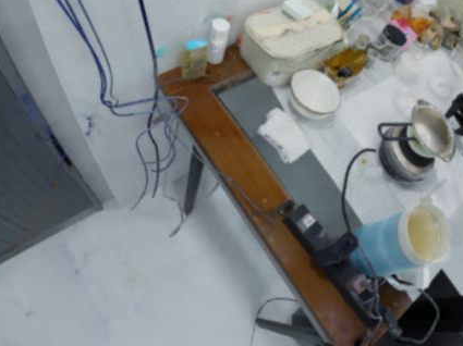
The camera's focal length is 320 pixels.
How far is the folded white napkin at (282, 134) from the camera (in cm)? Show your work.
True size ≈ 11.0 cm
Opposite edges: (265, 115), (301, 155)
Size in pixels = √((301 - 265)² + (155 - 115)²) = 54 px
Distance = focal length · true size / size in pixels = 320 · 11.0 / 54 = 65.2 cm
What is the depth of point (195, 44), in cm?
57.6
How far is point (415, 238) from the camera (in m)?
0.494
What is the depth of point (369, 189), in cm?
61.8
